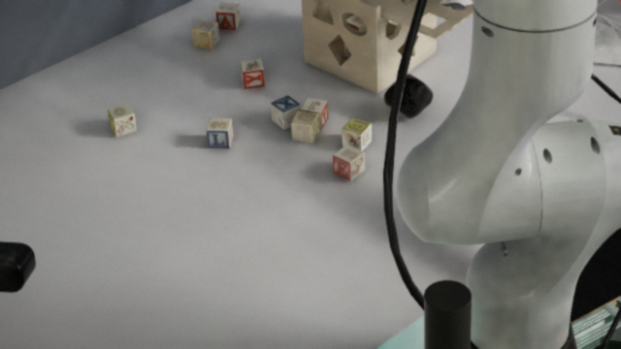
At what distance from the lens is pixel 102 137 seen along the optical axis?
1825 millimetres

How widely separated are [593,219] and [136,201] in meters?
0.668

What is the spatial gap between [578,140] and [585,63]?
101 mm

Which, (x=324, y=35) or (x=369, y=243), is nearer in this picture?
(x=369, y=243)

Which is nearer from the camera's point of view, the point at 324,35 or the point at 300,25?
the point at 324,35

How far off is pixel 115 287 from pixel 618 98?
2.369 ft

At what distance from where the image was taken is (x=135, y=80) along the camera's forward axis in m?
1.933

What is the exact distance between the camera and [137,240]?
1647 mm

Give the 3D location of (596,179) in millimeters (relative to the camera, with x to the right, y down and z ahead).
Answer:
(270, 5, 1245)

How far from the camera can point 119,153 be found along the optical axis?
1793 mm

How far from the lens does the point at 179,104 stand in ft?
6.170

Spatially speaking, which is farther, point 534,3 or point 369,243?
point 369,243

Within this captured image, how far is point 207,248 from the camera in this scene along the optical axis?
163.0 cm

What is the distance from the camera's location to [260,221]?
65.62 inches

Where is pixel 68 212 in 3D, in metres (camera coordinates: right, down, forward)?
(-0.312, 0.049, 1.697)

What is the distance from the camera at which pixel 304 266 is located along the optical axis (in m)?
1.597

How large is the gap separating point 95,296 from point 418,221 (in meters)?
0.487
